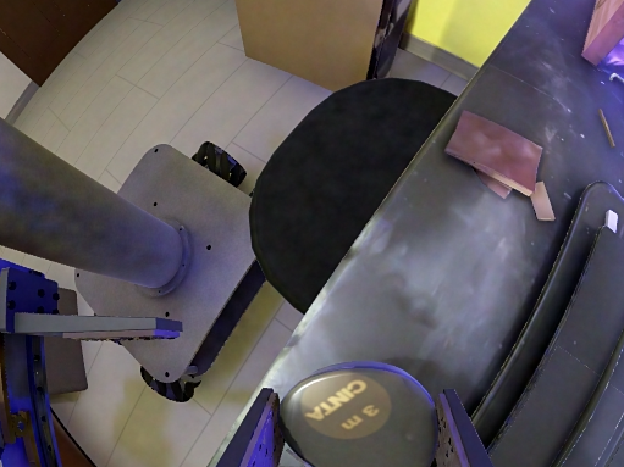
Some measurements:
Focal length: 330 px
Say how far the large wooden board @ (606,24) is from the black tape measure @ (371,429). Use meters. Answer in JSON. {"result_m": 0.369}
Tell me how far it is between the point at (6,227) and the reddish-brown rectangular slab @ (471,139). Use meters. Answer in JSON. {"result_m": 0.534}
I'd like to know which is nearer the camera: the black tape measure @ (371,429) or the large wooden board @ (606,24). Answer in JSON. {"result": "black tape measure"}
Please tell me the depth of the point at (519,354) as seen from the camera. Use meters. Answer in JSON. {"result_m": 0.157}
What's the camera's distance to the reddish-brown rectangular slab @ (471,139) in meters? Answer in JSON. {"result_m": 0.212}
